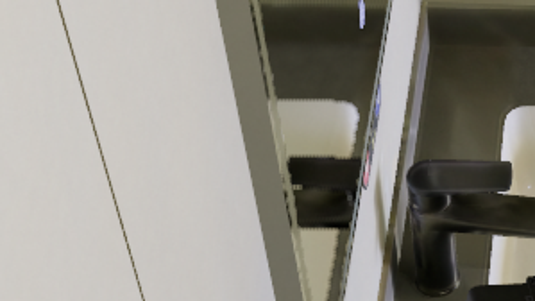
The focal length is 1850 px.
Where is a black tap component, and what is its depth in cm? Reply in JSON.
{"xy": [467, 181], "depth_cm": 175.9}
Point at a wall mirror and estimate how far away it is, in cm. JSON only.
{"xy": [303, 138], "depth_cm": 126.7}
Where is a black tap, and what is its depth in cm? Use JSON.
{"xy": [437, 255], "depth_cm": 182.6}
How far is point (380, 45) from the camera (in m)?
1.621
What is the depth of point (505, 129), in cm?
203.1
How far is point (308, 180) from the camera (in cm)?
129.3
